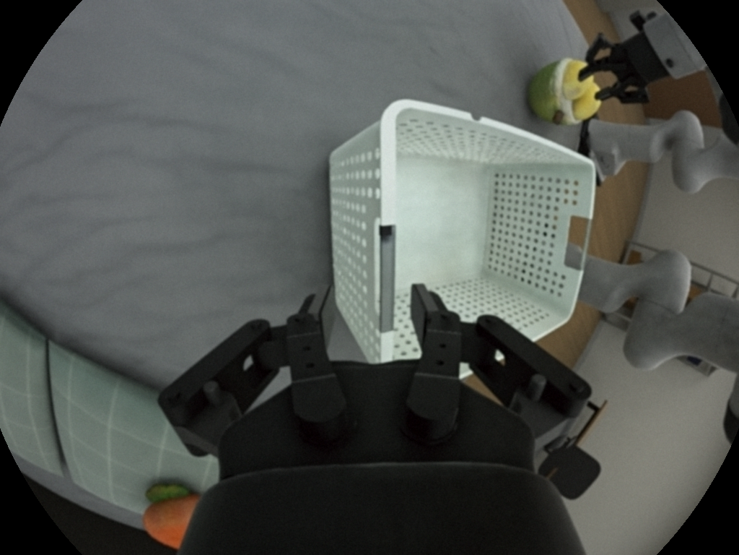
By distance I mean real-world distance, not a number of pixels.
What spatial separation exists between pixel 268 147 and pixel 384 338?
27.4cm

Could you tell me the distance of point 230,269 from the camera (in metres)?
0.336

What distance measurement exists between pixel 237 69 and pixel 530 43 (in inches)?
25.56

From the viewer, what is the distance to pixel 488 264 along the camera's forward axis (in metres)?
0.504

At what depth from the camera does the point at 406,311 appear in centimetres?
38.8

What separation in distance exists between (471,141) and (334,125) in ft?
0.604

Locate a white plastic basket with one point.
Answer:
[372, 213]

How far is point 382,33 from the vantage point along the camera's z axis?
0.995ft

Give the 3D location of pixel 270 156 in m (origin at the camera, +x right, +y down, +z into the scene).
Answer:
(-0.126, -0.154, 0.313)

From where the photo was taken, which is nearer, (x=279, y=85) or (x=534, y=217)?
(x=279, y=85)

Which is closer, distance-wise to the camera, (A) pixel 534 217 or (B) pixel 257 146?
(B) pixel 257 146

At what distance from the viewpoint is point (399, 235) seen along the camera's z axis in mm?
423

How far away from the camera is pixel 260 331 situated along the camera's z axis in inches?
4.03

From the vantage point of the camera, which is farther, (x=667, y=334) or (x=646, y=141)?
(x=646, y=141)

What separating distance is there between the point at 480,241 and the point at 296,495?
20.98 inches

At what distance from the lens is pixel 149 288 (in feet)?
0.957

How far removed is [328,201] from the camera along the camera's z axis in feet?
1.194

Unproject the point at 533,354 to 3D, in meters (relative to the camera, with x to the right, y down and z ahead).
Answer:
(0.057, 0.027, 0.081)
